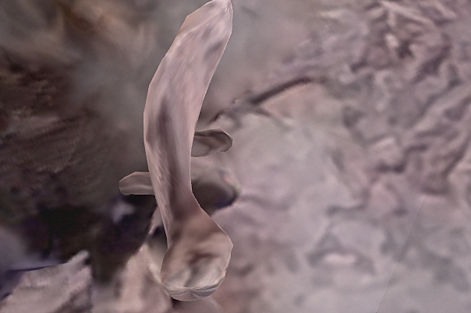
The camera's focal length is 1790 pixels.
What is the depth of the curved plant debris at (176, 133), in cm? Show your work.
Actual size ≈ 12.5 cm
Edge pixels: (176, 35), (176, 299)
Size in pixels = 299 − 35 = 264 px
Depth = focal length × actual size ÷ size in pixels = 1790 × 12.5 ÷ 264 = 84.8 cm
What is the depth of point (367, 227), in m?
0.884
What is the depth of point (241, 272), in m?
0.864
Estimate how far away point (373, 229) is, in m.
0.884
